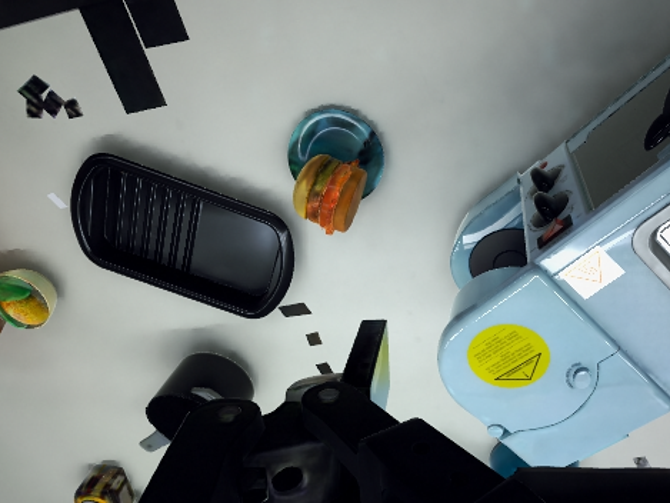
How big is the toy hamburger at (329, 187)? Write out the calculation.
Physical size: about 6.8 cm
Opposite edges: (317, 224), (338, 160)
Size in the image = sqrt((338 - 317)^2 + (224 - 160)^2) = 67 px
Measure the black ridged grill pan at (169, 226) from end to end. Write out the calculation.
Physical size: about 25.9 cm
Opposite edges: (70, 197), (292, 278)
Size in the image = sqrt((292 - 70)^2 + (278 - 197)^2) = 236 px
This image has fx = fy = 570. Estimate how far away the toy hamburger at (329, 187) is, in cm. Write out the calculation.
Depth = focal length * physical size / size in the image = 570 * 6.8 / 67 = 57.9 cm
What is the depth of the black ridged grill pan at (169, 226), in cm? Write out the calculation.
Depth = focal length * physical size / size in the image = 570 * 25.9 / 236 = 62.6 cm
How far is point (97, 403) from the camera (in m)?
0.84
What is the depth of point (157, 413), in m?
0.73
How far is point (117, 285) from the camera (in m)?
0.73
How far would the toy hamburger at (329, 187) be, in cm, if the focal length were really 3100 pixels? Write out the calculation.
Depth = focal length * physical size / size in the image = 3100 * 6.8 / 67 = 314.6 cm
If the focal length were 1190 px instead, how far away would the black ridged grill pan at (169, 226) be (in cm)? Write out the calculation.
Depth = focal length * physical size / size in the image = 1190 * 25.9 / 236 = 130.6 cm
